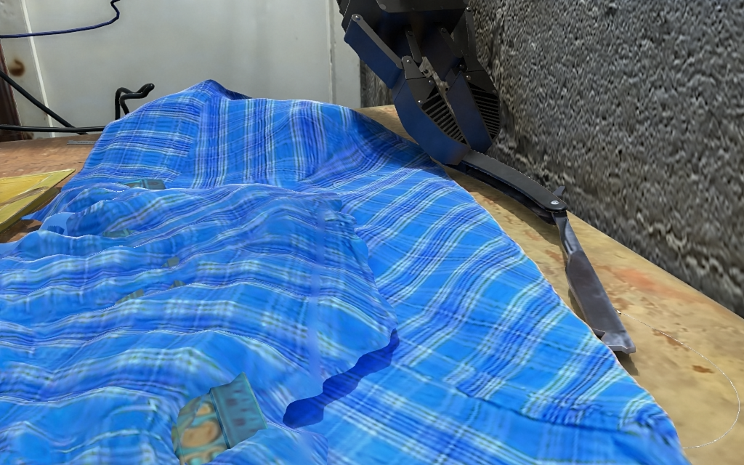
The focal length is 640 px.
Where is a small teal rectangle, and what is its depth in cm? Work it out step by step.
Pixel: (224, 407)
Opposite edges: (173, 447), (255, 398)
Apparent size = sqrt((255 - 173)**2 + (447 - 398)**2) = 96 px
True size ~ 3.1 cm
Depth = focal length * true size / apparent size = 640 * 3.1 / 96 = 20.7 cm
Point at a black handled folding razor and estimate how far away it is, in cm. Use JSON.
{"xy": [472, 161], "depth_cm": 44.5}
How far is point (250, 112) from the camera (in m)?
0.493
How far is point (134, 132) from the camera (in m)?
0.472
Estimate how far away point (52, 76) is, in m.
0.724
